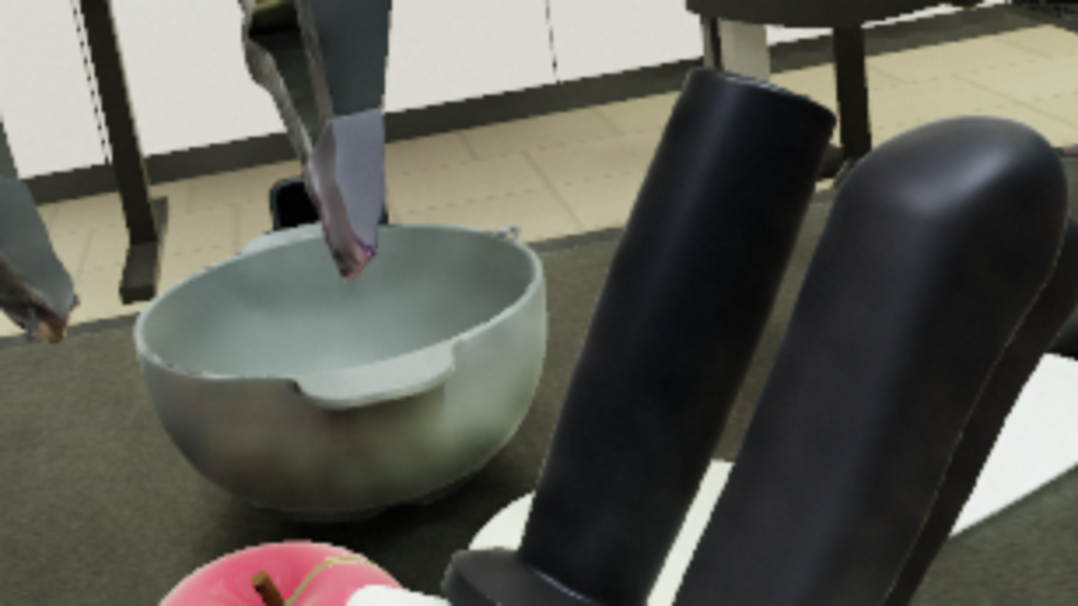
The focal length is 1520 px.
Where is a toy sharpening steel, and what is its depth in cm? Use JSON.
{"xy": [575, 604], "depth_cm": 13.6}
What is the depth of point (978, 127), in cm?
11.8
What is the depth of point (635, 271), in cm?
13.8
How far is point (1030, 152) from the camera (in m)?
0.115
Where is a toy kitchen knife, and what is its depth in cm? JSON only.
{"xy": [908, 303], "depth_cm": 11.3}
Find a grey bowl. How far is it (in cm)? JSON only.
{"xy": [299, 341], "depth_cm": 52.3}
